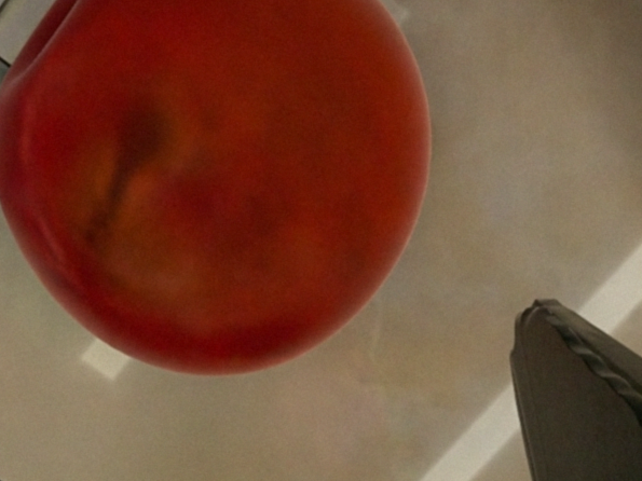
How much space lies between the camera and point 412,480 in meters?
0.240

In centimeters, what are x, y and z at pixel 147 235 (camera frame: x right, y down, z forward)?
(-2.5, -0.1, 13.9)

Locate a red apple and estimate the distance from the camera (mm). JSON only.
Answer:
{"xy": [205, 181], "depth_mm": 136}

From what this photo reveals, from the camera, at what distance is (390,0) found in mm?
203

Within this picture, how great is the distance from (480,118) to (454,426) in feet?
0.244

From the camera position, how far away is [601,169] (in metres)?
0.217

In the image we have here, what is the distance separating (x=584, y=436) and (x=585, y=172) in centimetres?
10.7

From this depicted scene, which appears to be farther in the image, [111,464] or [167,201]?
[111,464]

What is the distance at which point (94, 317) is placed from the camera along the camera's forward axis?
0.154 metres

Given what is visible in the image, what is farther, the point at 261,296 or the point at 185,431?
the point at 185,431

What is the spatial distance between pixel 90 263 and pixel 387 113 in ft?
0.165

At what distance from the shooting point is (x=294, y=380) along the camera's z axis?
22.9 cm

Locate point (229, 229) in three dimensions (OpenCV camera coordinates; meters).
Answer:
(-0.013, -0.002, 0.138)

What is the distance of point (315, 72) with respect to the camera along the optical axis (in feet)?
0.461

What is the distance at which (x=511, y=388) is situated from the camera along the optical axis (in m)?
0.233

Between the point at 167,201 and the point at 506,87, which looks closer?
the point at 167,201

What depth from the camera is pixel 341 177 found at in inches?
5.60
